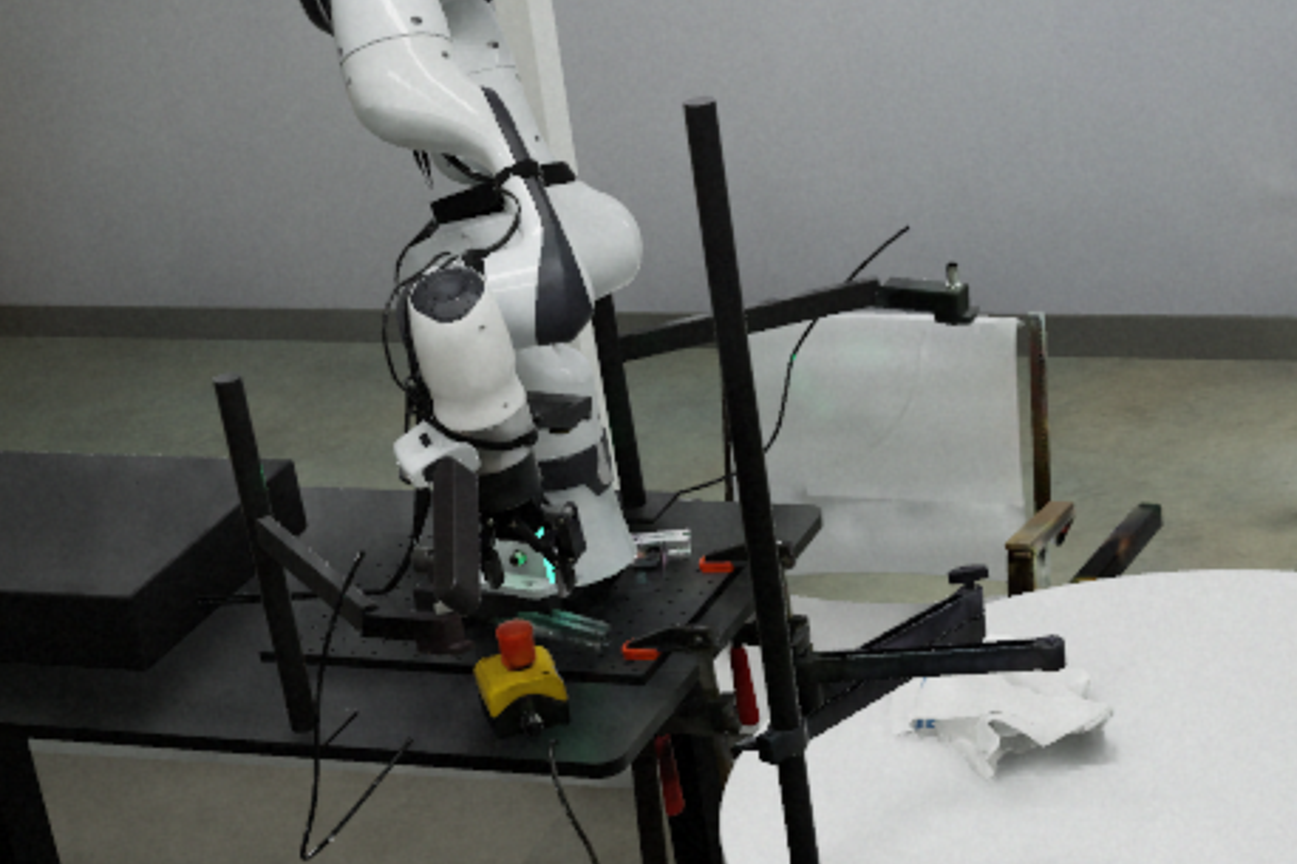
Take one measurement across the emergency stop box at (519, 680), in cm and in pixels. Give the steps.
Real span: about 8.2 cm
Opposite edges: (482, 700), (554, 663)
Apparent span = sqrt((554 - 482)^2 + (700 - 663)^2) = 81 px
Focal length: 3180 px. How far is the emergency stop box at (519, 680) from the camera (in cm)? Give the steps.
Depth = focal length * real span / apparent span = 3180 * 8.2 / 81 = 321.9 cm
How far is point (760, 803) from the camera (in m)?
3.122
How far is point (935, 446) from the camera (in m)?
4.153
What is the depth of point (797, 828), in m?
2.878
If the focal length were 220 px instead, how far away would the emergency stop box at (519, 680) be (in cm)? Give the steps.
Depth = focal length * real span / apparent span = 220 * 8.2 / 81 = 22.3 cm
